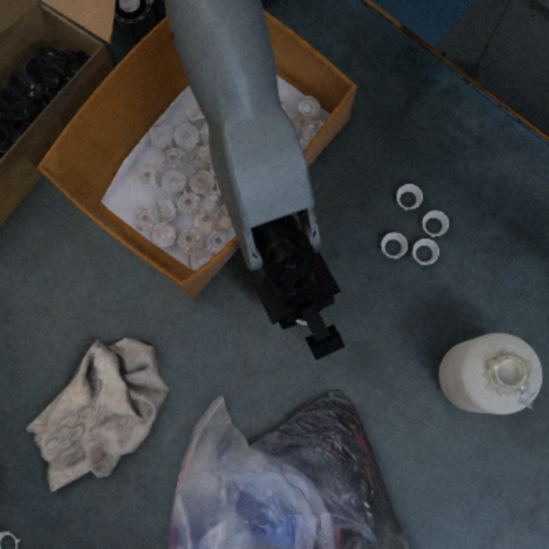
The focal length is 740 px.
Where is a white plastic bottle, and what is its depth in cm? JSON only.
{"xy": [493, 364], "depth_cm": 89.0}
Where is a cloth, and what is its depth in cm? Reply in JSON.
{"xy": [126, 374], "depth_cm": 110.9}
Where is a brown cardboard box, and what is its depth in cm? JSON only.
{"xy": [83, 181], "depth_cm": 110.9}
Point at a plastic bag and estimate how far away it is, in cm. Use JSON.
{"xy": [323, 465], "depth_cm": 102.3}
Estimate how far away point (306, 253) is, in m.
0.87
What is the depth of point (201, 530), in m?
1.01
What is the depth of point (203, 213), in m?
1.13
